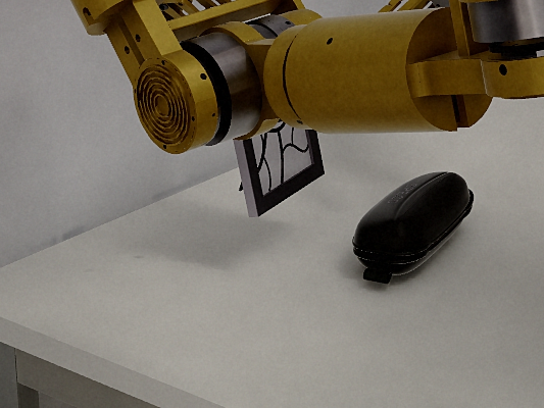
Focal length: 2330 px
the black glasses case seen at (429, 202) depth value (meters) = 2.08
distance from camera to pixel (393, 290) (meters) = 2.03
pixel (42, 159) camera range (meters) = 2.10
pixel (393, 290) to the black glasses case seen at (429, 202) dist (meters) = 0.10
farther from viewpoint pixel (528, 52) vs pixel (351, 262) = pixel (351, 262)
